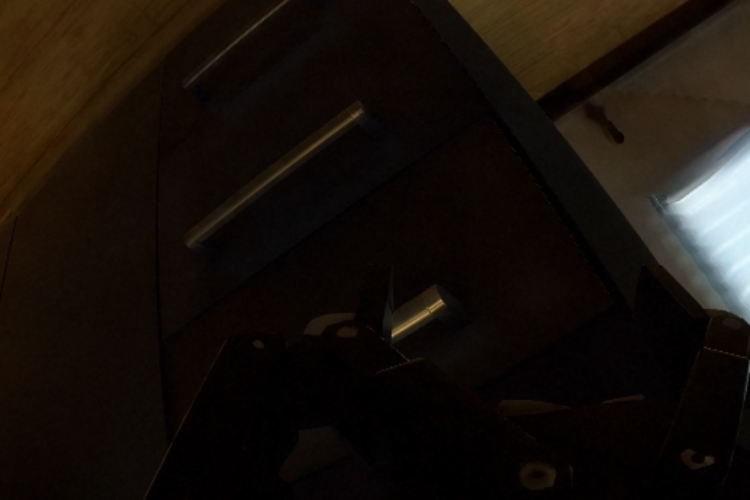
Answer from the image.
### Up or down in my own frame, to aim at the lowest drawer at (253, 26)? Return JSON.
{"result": "up"}

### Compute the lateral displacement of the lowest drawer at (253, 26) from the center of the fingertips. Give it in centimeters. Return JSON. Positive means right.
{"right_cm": -20.0}

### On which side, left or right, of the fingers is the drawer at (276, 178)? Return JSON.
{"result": "left"}

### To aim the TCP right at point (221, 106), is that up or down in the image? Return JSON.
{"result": "up"}

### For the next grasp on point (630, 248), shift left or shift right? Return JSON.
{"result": "right"}

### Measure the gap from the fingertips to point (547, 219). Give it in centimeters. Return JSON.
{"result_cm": 12.5}

